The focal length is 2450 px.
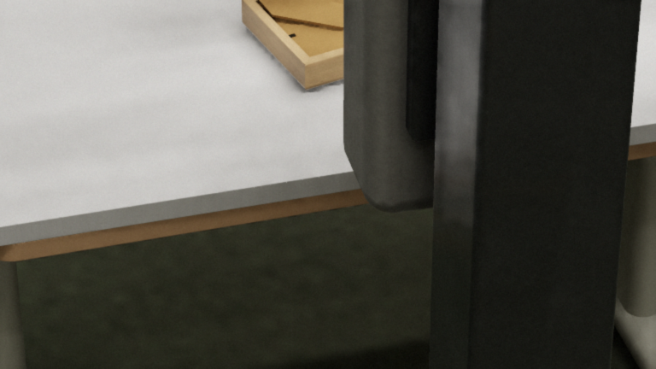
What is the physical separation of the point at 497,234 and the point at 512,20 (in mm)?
161

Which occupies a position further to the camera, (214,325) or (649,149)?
(214,325)

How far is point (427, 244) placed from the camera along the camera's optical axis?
2.867 meters

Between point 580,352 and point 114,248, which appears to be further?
point 114,248

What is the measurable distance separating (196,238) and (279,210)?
920 mm

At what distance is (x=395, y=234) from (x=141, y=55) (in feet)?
2.749

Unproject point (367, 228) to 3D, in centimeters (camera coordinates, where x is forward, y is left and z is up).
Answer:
(289.3, -4.7, -5.2)

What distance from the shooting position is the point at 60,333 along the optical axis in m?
2.736

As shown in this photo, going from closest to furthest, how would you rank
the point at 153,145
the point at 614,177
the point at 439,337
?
the point at 614,177
the point at 439,337
the point at 153,145

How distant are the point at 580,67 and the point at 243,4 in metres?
0.654

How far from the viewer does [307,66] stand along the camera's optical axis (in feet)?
6.674

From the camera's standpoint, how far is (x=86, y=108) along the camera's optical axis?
2033 millimetres

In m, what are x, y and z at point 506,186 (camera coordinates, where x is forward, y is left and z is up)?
(1.549, -0.113, -0.001)

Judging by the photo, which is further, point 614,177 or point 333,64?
point 333,64

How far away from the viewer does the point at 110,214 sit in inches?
75.66

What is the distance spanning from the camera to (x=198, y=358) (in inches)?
106.31

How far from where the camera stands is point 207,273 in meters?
2.823

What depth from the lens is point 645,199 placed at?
2607 millimetres

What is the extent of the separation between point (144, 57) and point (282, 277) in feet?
2.493

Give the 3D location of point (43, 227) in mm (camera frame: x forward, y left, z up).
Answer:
(1912, 221, -34)

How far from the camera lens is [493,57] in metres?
1.489

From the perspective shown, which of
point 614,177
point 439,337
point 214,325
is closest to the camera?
point 614,177

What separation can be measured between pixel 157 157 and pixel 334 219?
94.6 centimetres
